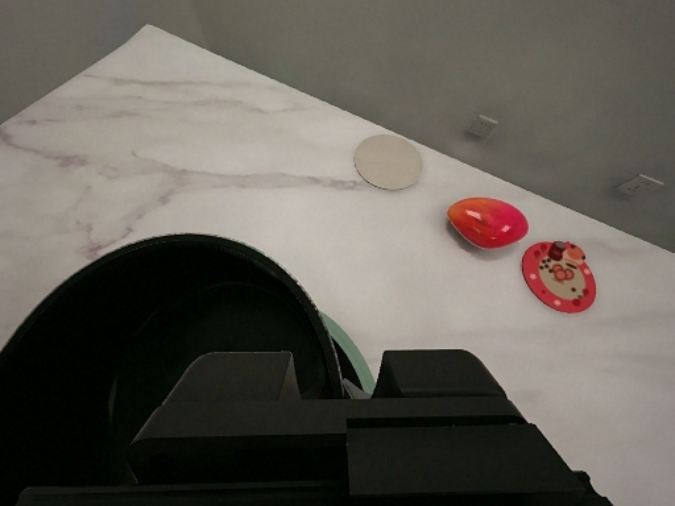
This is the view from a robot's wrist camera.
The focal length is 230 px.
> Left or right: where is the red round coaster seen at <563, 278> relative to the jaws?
right
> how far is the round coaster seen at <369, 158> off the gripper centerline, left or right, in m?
right: 0.070 metres
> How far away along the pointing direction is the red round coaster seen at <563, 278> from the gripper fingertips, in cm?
19.1 centimetres
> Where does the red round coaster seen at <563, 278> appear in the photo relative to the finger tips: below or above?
above
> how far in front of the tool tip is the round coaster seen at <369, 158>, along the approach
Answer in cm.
32.9 centimetres
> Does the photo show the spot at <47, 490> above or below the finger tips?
below
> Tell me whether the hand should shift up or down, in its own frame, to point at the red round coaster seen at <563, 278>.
down
